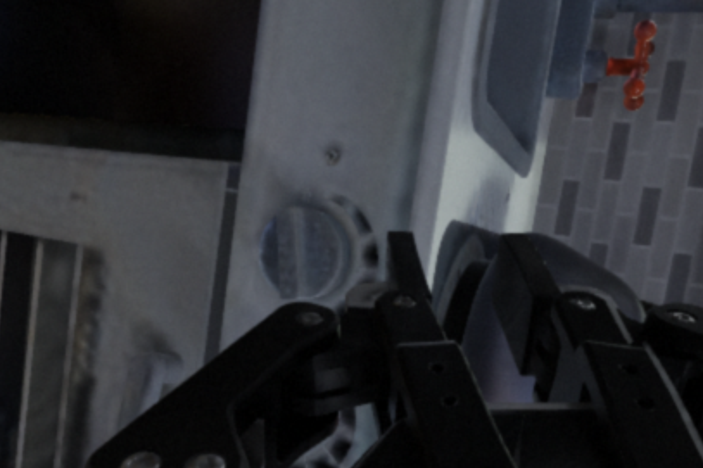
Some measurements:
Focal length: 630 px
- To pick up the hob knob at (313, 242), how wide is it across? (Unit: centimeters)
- It measures about 4.1 cm.
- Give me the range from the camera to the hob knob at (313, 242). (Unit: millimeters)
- About 266 mm from the camera.
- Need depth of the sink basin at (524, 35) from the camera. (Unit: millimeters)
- 403 mm or so.
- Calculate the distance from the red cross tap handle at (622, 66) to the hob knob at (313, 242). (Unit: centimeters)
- Around 27.3 cm.
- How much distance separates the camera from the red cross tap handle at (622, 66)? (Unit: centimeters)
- Roughly 40.7 cm.
